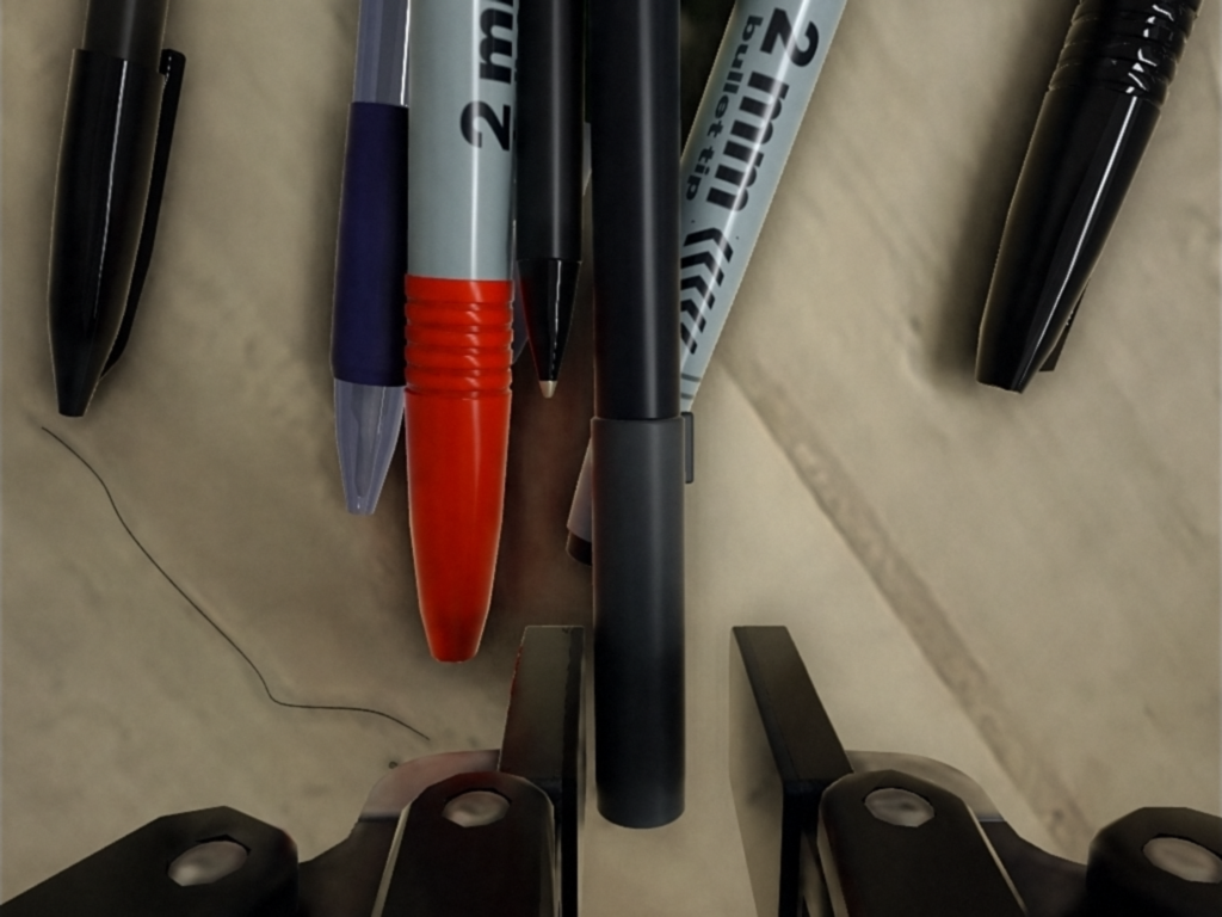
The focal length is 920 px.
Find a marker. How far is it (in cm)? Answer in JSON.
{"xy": [481, 122], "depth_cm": 10.3}
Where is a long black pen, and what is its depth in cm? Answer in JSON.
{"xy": [625, 122], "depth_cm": 10.0}
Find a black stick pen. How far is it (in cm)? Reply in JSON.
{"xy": [556, 229], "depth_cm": 10.6}
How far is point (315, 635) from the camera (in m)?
0.13
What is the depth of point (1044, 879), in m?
0.07
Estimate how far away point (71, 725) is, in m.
0.14
